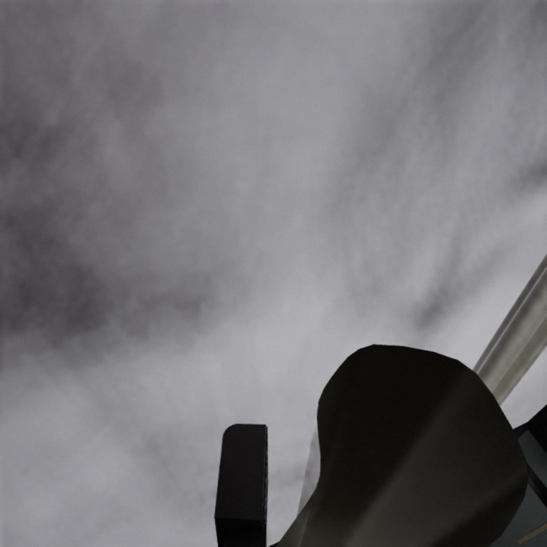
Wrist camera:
Guess how far pixel (347, 211) is from the lens. Give it in inches.
Answer: 4.3 inches.
Is pixel (260, 200) nearer the camera than pixel (199, 49) is? True or false?
Answer: False.
What's the z-distance of pixel (145, 224) from the camera? Give it in inches.
Answer: 3.4 inches.
